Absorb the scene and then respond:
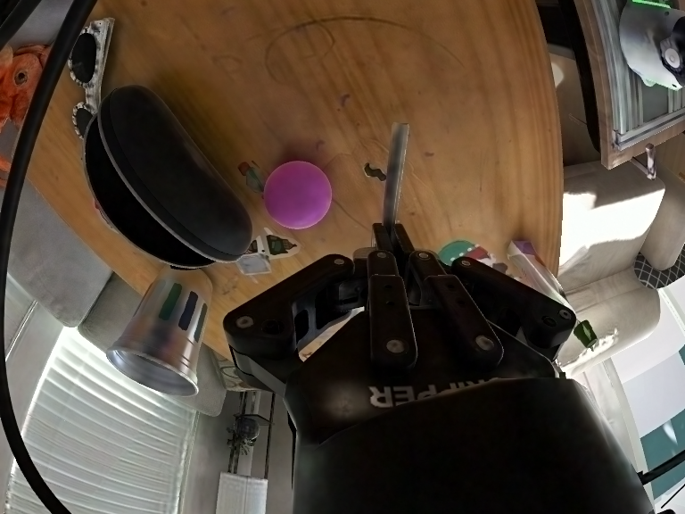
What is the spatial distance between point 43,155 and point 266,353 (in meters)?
0.340

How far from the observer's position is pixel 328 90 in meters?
0.180

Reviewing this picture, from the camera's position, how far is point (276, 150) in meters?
0.210

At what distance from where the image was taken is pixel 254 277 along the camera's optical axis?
308 mm

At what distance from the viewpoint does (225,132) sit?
0.198 metres

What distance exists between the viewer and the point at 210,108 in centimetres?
18.4

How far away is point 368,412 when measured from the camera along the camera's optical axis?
62 millimetres

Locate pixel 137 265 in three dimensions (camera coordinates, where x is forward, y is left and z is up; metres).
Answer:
(0.297, 0.245, -0.010)

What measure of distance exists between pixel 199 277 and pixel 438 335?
10.70 inches

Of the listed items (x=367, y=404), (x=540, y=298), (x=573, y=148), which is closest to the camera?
(x=367, y=404)

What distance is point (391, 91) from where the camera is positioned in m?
0.179

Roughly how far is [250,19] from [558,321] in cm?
23.0

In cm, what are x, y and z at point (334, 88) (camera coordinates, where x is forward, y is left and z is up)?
(17.9, 0.6, 11.4)

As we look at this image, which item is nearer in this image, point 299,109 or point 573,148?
point 299,109

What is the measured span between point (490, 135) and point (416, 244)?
0.400ft

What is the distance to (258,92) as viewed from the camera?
178mm

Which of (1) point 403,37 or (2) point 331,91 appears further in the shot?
(2) point 331,91
